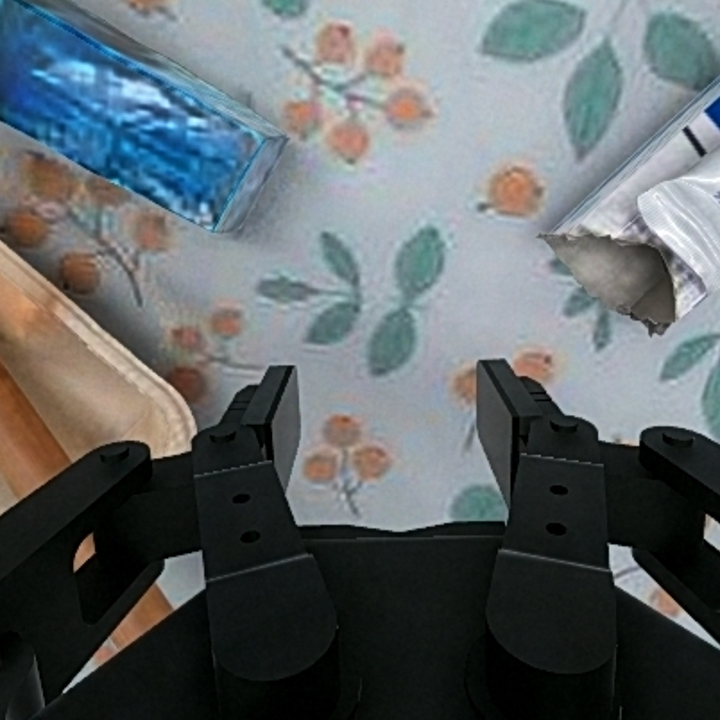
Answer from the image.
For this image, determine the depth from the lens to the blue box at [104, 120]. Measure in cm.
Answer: roughly 21.4 centimetres
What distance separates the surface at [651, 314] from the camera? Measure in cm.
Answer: roughly 25.6 centimetres
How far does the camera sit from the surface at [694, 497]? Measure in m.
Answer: roughly 0.096 metres
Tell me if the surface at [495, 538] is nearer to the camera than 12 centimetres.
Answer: yep
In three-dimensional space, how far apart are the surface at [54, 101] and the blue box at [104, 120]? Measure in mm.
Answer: roughly 20 millimetres
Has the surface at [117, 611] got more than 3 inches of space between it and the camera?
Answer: yep
